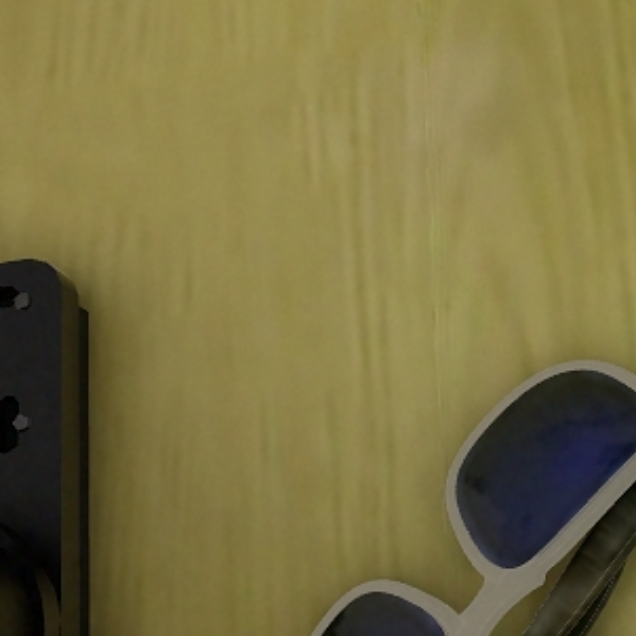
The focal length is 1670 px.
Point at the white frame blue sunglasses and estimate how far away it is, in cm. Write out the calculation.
Location: (514, 464)
Opposite edges: (450, 469), (610, 598)
Size in pixels = sqrt((610 - 450)**2 + (598 - 469)**2) = 206 px
Physical size ~ 5.1 cm
Distance = focal length * physical size / size in pixels = 1670 * 5.1 / 206 = 41.3 cm
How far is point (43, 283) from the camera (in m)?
0.444
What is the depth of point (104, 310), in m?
0.464
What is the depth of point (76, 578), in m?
0.429
